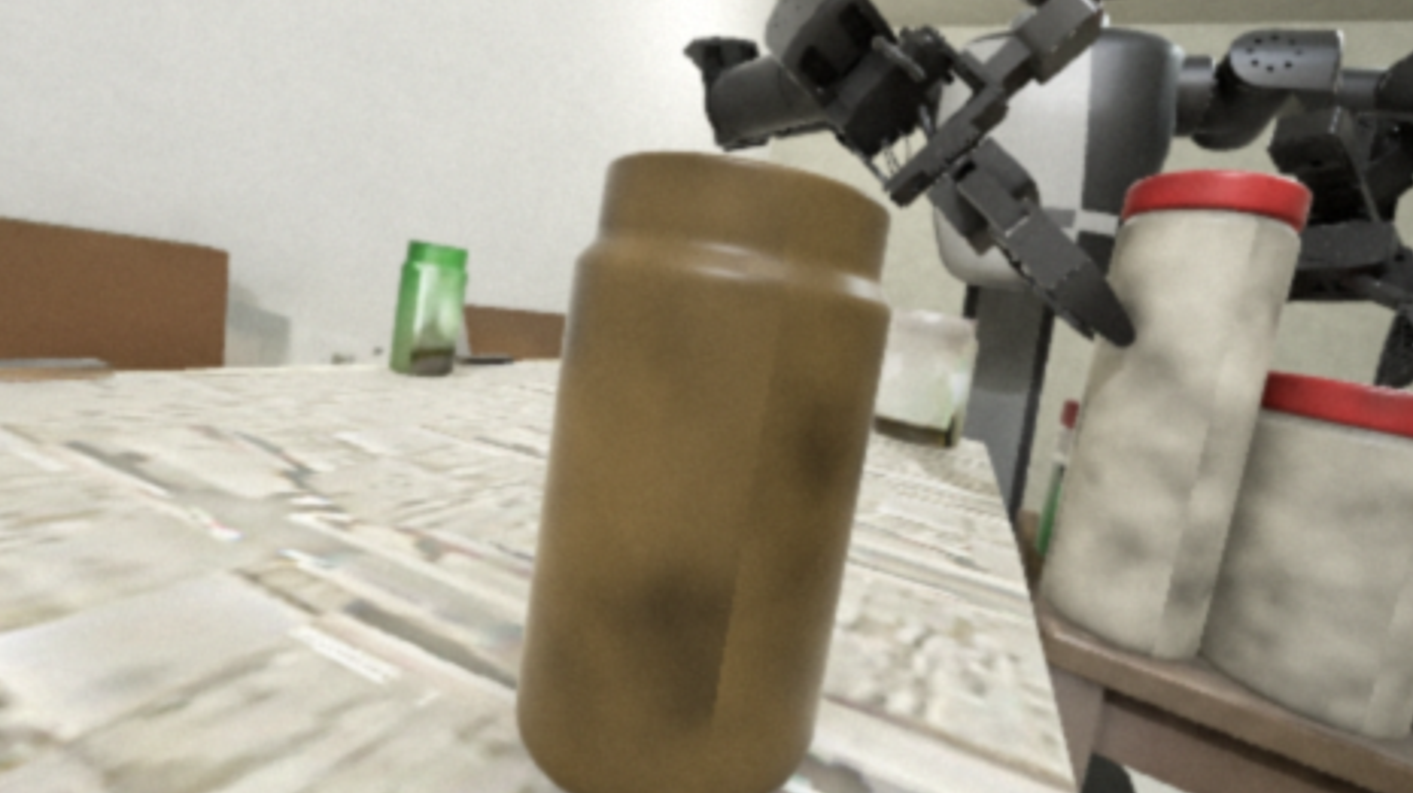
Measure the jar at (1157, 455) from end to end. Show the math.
Physical span ~ 26.6 cm
Opposite edges: (1113, 643), (1225, 170)
Span in the image = sqrt((1225 - 1113)**2 + (643 - 170)**2) = 486 px
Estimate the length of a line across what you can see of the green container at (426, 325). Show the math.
Physical span ~ 13.2 cm
Opposite edges: (419, 376), (438, 243)
Span in the image = sqrt((438 - 419)**2 + (376 - 243)**2) = 134 px
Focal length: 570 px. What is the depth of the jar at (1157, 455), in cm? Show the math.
Distance from the camera = focal length * physical span / span in the image = 570 * 26.6 / 486 = 31.2 cm
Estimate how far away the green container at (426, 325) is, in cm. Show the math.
Distance from the camera = focal length * physical span / span in the image = 570 * 13.2 / 134 = 56.1 cm
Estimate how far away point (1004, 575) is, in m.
0.300
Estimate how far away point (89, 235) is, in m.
1.122
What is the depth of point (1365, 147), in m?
0.493
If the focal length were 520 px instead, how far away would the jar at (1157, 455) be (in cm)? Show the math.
Distance from the camera = focal length * physical span / span in the image = 520 * 26.6 / 486 = 28.5 cm
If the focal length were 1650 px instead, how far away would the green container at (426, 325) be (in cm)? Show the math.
Distance from the camera = focal length * physical span / span in the image = 1650 * 13.2 / 134 = 162.5 cm
